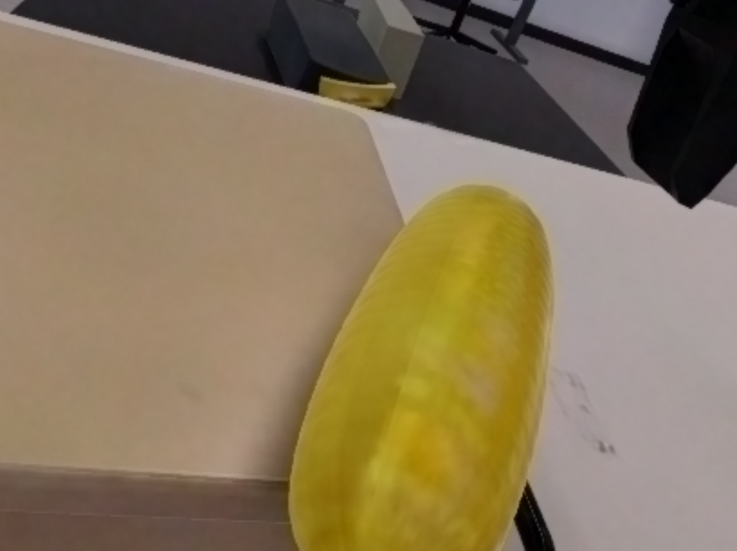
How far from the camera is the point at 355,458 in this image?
2.78 inches

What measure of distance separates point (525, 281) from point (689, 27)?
0.270 feet

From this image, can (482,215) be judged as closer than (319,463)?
No

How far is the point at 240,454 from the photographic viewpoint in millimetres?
98

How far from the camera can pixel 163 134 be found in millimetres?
165

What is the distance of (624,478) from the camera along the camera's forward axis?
0.282m

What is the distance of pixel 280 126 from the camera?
0.192 m

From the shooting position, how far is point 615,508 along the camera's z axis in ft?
0.872

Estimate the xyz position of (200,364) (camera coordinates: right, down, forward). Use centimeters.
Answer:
(-2.7, 1.4, 10.9)

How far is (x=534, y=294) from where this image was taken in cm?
10.1

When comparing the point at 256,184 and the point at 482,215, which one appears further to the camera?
the point at 256,184

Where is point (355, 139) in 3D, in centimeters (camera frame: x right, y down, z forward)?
(-0.4, -4.3, 20.4)

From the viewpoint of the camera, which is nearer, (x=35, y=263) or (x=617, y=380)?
(x=35, y=263)

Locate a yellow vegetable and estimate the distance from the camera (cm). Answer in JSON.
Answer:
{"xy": [435, 384], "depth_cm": 7.6}

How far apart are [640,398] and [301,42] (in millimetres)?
491

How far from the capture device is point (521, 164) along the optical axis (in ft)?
1.803

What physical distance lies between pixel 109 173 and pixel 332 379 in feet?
0.286

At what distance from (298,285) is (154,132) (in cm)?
6.3
